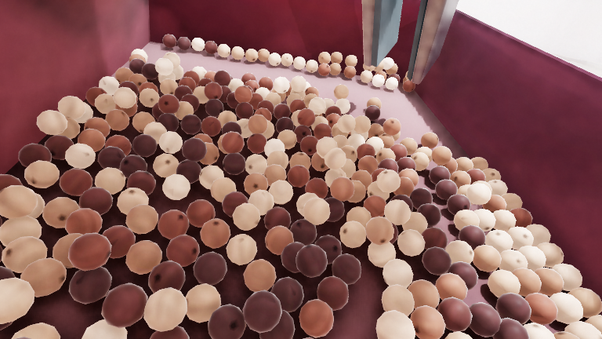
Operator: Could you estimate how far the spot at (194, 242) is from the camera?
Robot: 0.083 m
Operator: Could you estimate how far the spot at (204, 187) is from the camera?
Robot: 0.110 m
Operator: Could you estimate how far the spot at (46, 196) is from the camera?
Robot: 0.095 m
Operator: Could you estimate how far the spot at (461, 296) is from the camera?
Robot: 0.086 m
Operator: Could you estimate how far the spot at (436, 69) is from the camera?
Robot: 0.201 m
